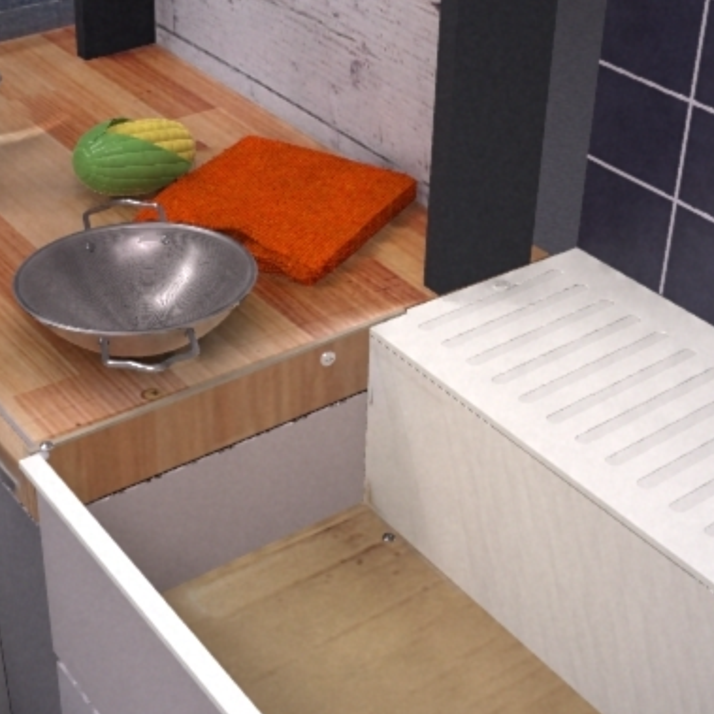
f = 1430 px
Now find how far the orange cloth at x=275, y=219 is from the silver metal container at x=179, y=277. -> That's roughly 7.2 cm.
Quick one: pixel x=379, y=38 nearer the lens than pixel x=496, y=36? -> no
Quick one: depth of the orange cloth at x=275, y=219? -> Around 68.2 cm.
Could you estimate how far pixel x=112, y=530 is from the camera? -> Estimated at 58.4 cm.
How far do you reckon pixel x=545, y=411 is from pixel x=486, y=673? -> Estimated: 10.9 cm.
In three-dimensional space, how far apart are pixel x=379, y=38 and pixel x=236, y=509? -> Approximately 24.9 cm.
